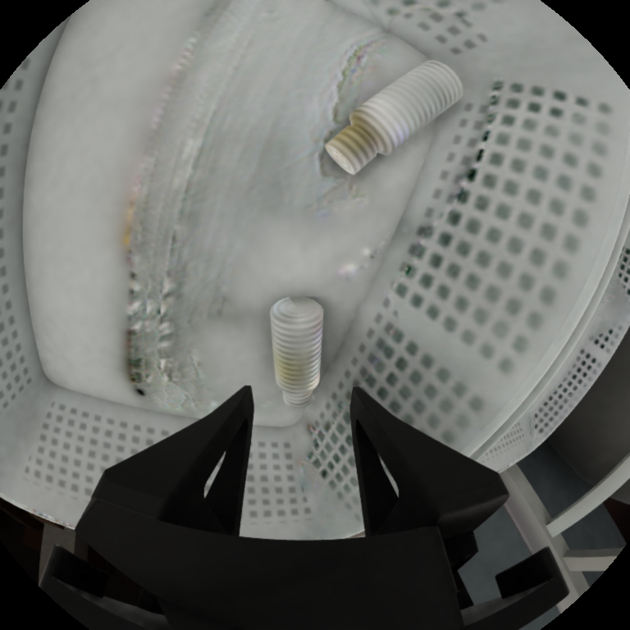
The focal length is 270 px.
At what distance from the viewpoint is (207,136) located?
0.097m

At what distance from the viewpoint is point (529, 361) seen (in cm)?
8.6

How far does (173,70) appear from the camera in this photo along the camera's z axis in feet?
0.238

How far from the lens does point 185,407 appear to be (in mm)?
182

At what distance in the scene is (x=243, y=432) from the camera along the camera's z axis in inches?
3.85

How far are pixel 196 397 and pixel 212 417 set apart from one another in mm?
122

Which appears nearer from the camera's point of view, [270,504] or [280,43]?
[280,43]

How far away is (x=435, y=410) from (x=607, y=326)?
1.125 feet

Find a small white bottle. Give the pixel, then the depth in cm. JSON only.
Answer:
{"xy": [301, 346], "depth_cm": 13.9}

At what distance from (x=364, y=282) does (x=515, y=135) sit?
0.401ft

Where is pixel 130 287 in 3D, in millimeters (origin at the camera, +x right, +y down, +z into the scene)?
(-104, -15, 124)

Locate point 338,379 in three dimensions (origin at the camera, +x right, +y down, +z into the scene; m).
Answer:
(0.017, 0.046, 0.185)

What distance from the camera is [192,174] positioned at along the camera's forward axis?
105 millimetres

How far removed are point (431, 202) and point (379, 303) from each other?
0.219ft

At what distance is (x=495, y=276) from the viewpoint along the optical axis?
0.100 meters

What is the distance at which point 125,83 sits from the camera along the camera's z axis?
0.222 ft

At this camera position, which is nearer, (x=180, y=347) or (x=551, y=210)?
(x=551, y=210)

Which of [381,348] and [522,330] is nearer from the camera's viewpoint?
[522,330]
